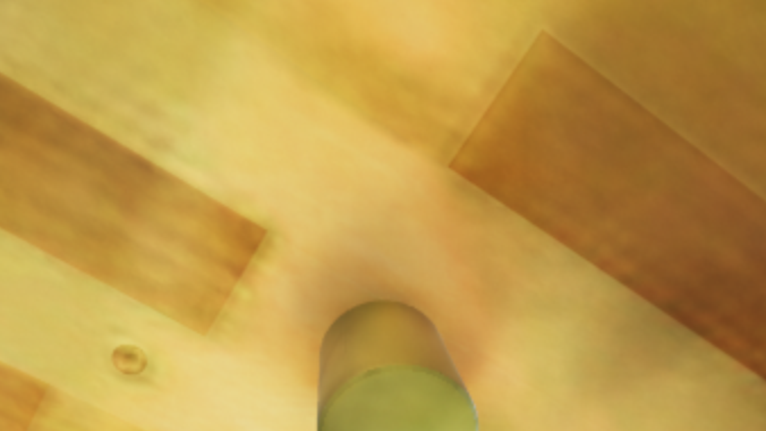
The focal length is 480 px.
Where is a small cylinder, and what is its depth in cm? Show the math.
Position in the image: (384, 416)
Opposite edges: (317, 399), (473, 399)
Span in the image = 473 - 317 = 156 px
Physical span ≈ 2.7 cm
Distance = focal length × physical span / span in the image = 480 × 2.7 / 156 = 8.3 cm
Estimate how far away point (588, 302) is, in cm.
10.8
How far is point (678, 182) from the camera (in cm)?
9.9
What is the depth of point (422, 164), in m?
0.10
